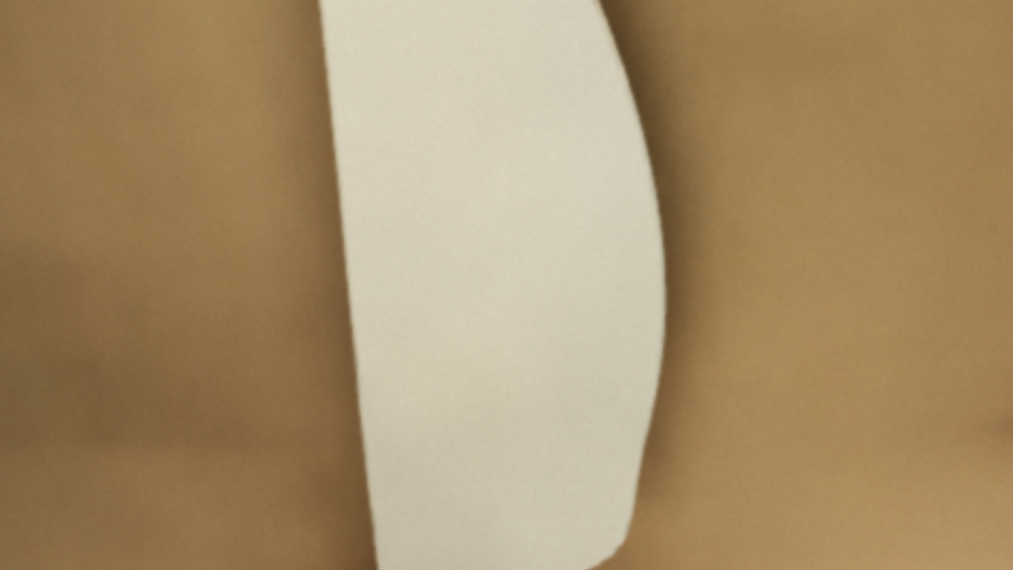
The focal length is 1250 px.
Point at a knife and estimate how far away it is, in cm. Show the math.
Position in the image: (522, 397)
Endpoints: (346, 261), (662, 256)
Apparent size = √((662 - 346)² + (261 - 256)²) = 316 px
Physical size ≈ 2.3 cm
Depth = focal length × physical size / apparent size = 1250 × 2.3 / 316 = 9.1 cm
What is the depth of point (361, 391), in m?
0.098
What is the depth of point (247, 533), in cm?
12.9
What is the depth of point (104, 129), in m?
0.106
